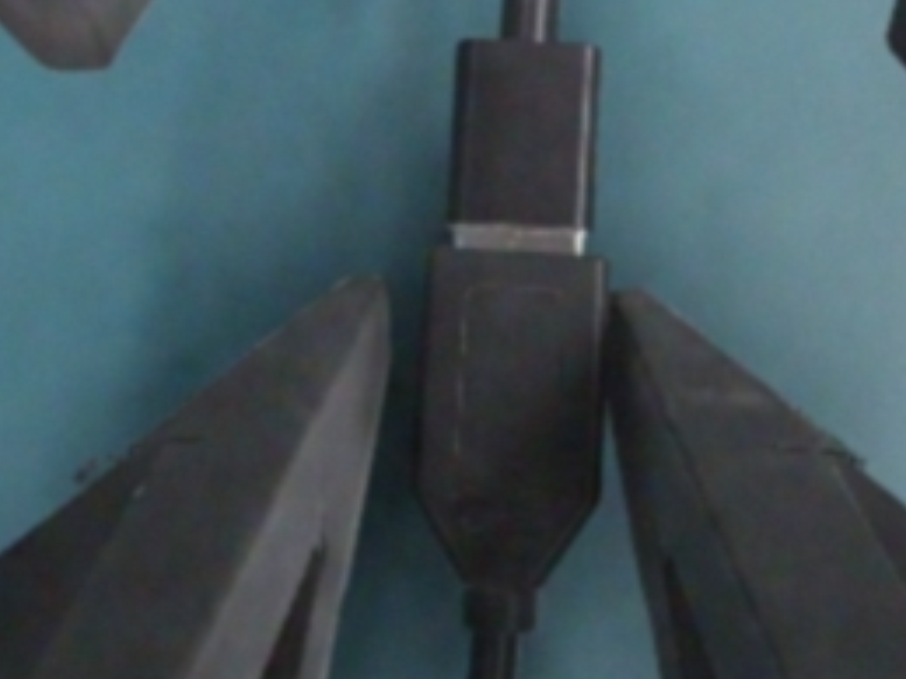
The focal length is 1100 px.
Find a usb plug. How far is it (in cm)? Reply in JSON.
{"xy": [540, 89], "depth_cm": 10.3}
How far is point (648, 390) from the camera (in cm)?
8.5
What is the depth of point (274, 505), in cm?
7.0
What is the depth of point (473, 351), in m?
0.097
